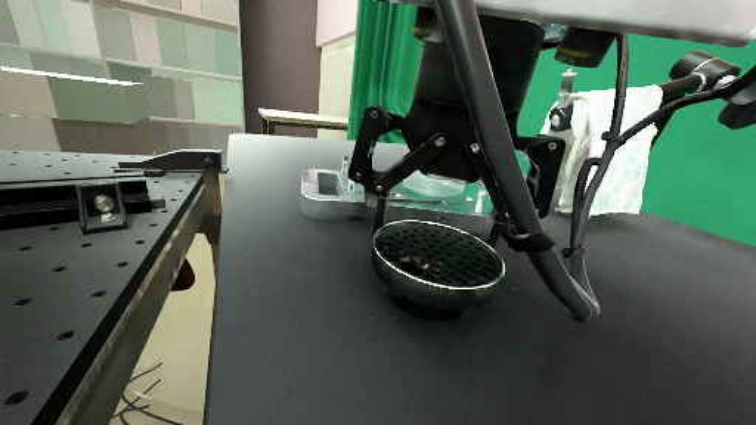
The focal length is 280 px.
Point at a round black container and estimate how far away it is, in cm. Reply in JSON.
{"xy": [409, 291], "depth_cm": 15.8}
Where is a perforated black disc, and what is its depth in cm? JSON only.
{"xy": [427, 266], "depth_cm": 17.2}
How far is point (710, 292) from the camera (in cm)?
26.0
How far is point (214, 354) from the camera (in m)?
0.136
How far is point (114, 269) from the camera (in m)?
0.173
